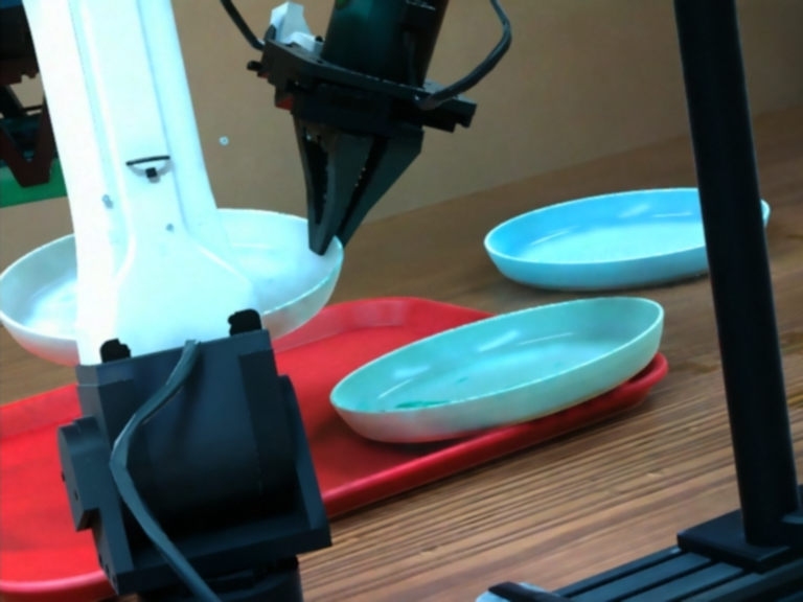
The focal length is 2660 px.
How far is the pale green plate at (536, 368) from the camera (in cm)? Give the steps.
True size: about 17.2 cm
Opposite edges: (340, 414), (661, 328)
Apparent size = sqrt((661 - 340)^2 + (414 - 328)^2) = 332 px
Distance = focal length * true size / apparent size = 2660 * 17.2 / 332 = 137.8 cm
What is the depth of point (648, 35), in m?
2.044
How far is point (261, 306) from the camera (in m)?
1.373
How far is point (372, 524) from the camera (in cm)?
128.5
